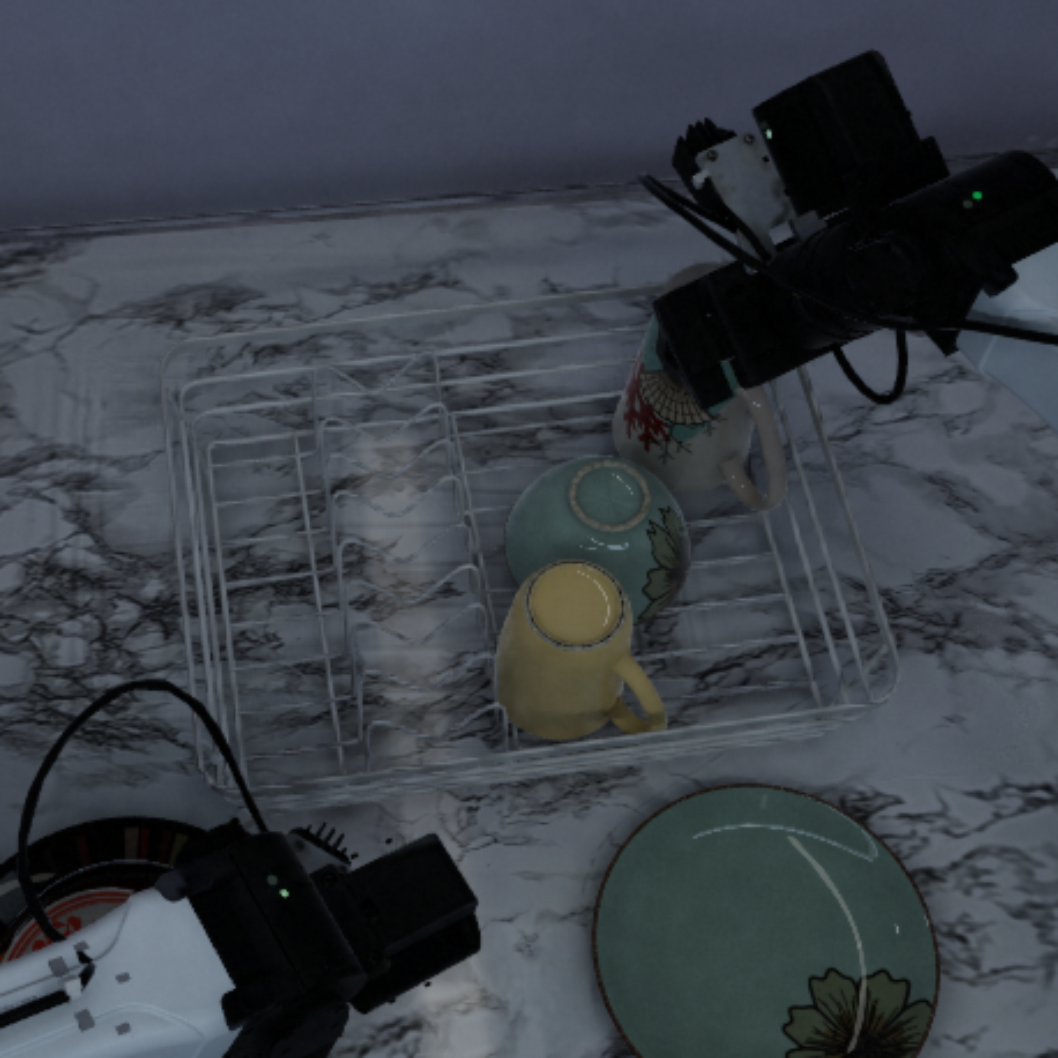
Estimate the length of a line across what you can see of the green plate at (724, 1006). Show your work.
Physical size ≈ 20.1 cm
Edge pixels: (591, 945), (937, 945)
Size in pixels = 937 − 591 = 346 px
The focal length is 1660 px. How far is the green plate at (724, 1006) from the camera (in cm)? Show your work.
Distance = focal length × physical size ÷ size in pixels = 1660 × 20.1 ÷ 346 = 96.4 cm
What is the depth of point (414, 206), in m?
1.279
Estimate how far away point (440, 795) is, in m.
1.032
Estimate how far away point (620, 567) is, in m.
1.025
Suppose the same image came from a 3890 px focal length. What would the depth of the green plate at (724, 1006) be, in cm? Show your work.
Distance = focal length × physical size ÷ size in pixels = 3890 × 20.1 ÷ 346 = 226.0 cm
